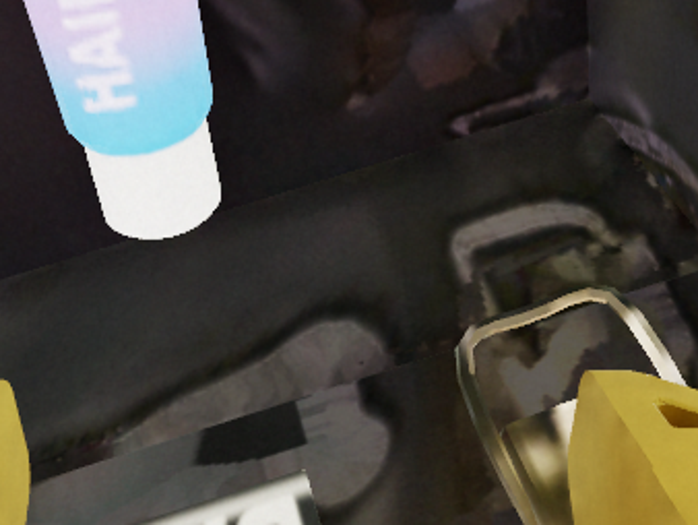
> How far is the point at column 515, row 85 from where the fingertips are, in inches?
About 5.5 in
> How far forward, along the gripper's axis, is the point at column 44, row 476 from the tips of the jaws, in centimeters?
About 5.4 cm
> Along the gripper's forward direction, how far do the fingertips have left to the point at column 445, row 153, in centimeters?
About 12.6 cm
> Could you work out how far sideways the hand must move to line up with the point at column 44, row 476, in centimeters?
Left 4.7 cm
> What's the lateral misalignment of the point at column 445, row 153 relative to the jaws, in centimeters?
Right 3.1 cm
